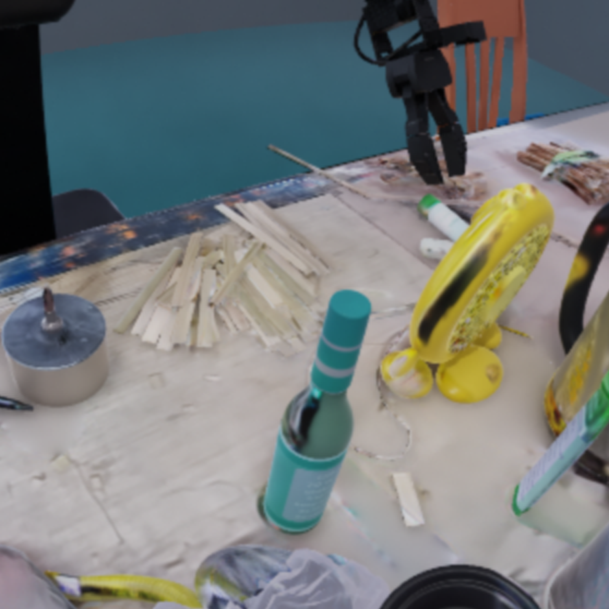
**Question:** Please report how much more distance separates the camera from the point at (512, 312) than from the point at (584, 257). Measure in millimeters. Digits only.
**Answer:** 155

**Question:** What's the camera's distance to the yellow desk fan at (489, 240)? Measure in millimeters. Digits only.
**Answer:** 479

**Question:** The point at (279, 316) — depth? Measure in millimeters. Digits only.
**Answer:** 652

